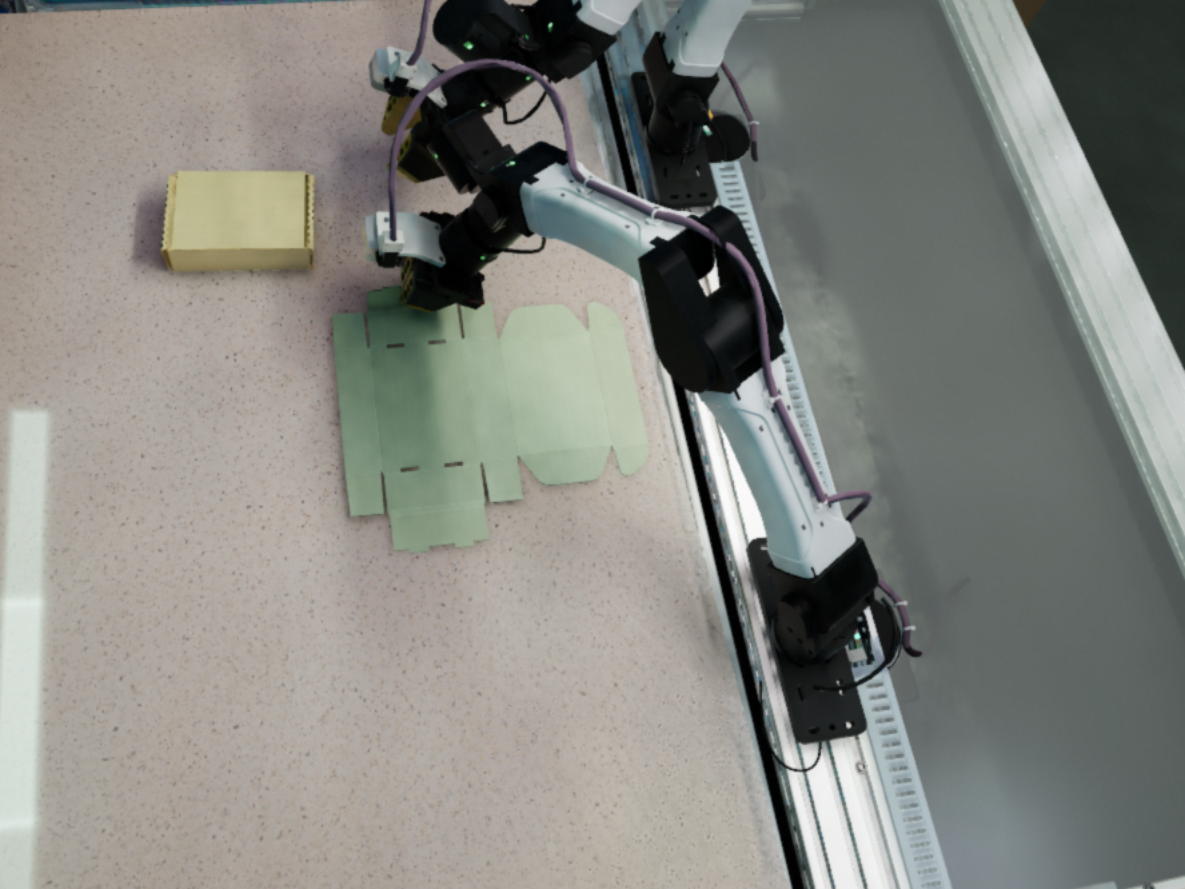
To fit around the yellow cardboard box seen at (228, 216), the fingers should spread 0.16 m.
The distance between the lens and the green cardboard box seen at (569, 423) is 1.24 m.
